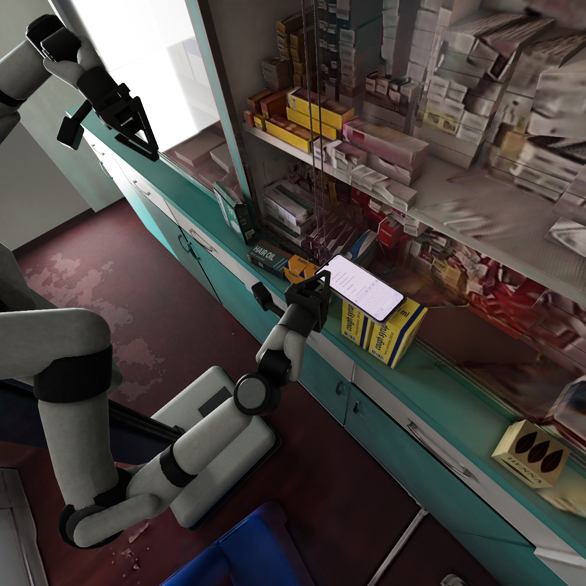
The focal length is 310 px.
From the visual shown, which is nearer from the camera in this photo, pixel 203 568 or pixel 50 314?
pixel 50 314

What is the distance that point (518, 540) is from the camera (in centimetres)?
69.4

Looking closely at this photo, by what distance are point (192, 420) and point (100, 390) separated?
1.051m

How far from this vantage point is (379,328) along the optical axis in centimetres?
59.8

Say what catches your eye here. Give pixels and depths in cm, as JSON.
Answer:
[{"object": "teal cabinet door", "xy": [463, 503], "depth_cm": 82.4}, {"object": "small cream box", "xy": [520, 456], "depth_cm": 51.3}, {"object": "smartphone", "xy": [381, 310], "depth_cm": 53.4}]

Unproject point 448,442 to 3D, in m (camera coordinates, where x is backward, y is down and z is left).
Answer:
(-0.647, 0.315, -0.327)

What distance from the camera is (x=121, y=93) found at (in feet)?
1.628

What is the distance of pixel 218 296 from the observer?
178.2cm

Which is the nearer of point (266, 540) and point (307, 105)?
point (307, 105)

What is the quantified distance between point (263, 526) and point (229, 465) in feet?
0.857

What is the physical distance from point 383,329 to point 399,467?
78.1cm

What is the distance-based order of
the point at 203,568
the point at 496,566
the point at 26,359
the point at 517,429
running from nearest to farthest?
the point at 26,359 → the point at 517,429 → the point at 203,568 → the point at 496,566

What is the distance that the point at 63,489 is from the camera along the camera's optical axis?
42.2cm

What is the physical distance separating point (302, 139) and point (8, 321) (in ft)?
1.766

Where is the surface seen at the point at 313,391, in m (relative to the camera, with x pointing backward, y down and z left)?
(-1.429, 0.458, -0.095)

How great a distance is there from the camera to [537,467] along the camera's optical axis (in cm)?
50.2

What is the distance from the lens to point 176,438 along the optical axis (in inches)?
46.29

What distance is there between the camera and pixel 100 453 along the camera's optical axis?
434 mm
